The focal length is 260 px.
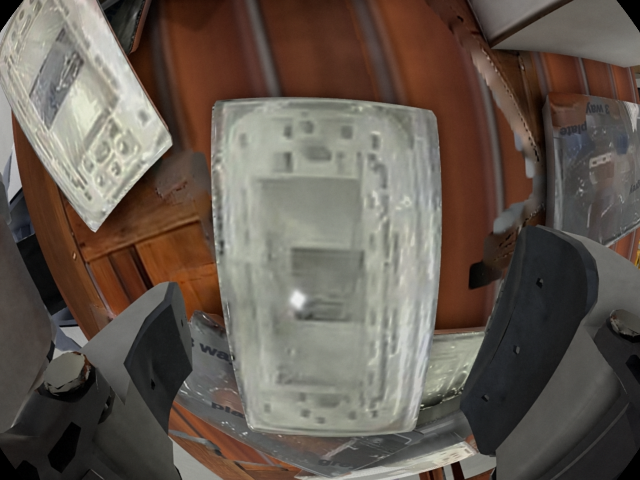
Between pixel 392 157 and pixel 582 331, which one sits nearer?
pixel 582 331

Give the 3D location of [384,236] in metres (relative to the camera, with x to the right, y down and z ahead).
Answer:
(0.020, -0.001, 0.081)

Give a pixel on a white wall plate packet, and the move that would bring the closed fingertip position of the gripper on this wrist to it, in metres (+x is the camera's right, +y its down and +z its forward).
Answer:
[67,111], offset (-0.107, -0.069, -0.015)

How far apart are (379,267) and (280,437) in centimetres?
11.0

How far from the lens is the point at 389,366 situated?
0.083 m

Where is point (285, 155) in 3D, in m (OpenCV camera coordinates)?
(-0.011, -0.026, 0.079)

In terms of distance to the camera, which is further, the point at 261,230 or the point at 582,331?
the point at 261,230

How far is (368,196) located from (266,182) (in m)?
0.032

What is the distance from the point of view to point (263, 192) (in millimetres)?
80

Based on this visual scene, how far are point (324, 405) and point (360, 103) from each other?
0.108 m

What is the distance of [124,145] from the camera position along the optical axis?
73 millimetres

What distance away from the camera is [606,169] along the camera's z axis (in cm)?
7.8

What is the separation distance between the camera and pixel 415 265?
81 mm

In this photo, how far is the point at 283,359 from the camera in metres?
0.084

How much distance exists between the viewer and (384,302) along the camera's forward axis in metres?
0.082

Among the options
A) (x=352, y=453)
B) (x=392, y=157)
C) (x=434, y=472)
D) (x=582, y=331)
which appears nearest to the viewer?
(x=582, y=331)

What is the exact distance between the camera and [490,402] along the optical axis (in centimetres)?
5.0

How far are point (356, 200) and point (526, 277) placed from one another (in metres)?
0.053
